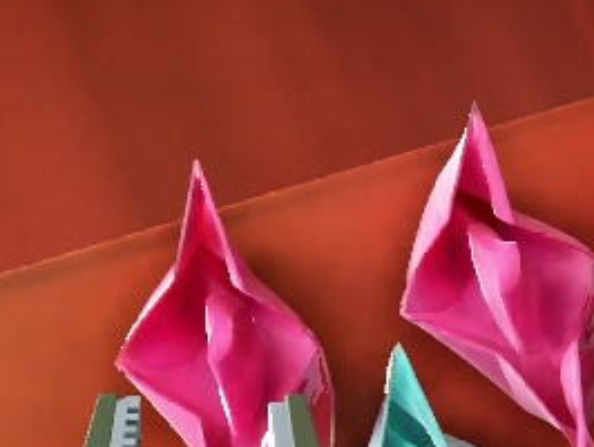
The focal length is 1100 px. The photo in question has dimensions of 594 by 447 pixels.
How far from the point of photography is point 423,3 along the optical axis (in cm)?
111.9

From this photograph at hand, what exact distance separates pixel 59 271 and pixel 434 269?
0.087 metres

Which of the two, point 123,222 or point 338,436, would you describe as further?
point 123,222

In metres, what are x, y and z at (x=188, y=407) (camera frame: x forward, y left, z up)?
(0.242, 0.024, -0.040)

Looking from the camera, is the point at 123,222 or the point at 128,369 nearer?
the point at 128,369

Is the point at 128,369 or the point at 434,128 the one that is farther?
the point at 434,128

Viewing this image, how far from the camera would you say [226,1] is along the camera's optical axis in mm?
1088

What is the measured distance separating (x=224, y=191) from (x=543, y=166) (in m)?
0.774

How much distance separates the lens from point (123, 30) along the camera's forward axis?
3.492 ft

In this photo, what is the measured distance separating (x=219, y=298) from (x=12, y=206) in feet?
2.630

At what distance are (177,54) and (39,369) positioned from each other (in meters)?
0.847

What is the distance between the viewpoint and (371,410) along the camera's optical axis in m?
0.253

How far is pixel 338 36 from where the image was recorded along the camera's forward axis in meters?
1.096

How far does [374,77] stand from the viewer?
109.0 centimetres

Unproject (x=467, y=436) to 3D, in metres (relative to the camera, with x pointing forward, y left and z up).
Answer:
(0.255, -0.038, -0.048)

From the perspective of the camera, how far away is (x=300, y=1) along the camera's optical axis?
110.0 cm

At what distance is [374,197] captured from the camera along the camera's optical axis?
10.49 inches
